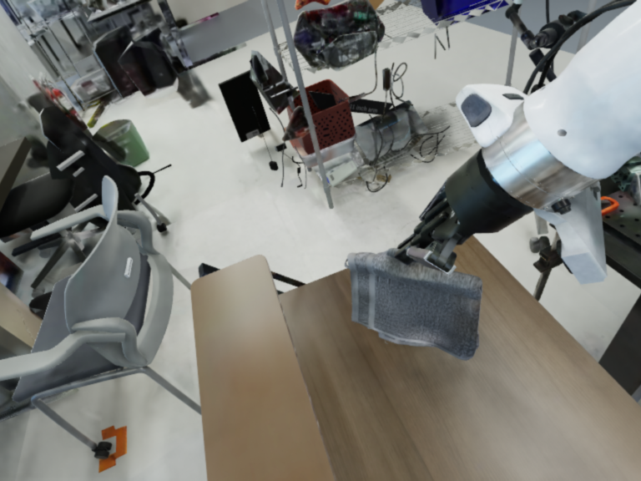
1. Give me the range from the camera to pixel (514, 12). Answer in centimetres. A rough figure will do.
Looks like 75 cm.
2. How much more distant than the grey towel located at (409, 316) is the chair located at (116, 279)? Answer in centimetres. A rough figure will do.
By about 43 cm.
3. hey which is further back, pixel (414, 212) or pixel (620, 252)
Pixel (414, 212) is further.
4. Give the depth of pixel (531, 366) relative to the camera. Answer in centimetres. A rough figure will do.
Pixel (531, 366) sits about 60 cm away.
5. Give the depth of pixel (258, 262) relative to the camera. Answer in centimetres. A rough figure will do.
About 67 cm from the camera.
6. How far off is pixel (208, 302) from whoever took this picture? Answer in centimetres. A rough figure will do.
It's 63 cm away.
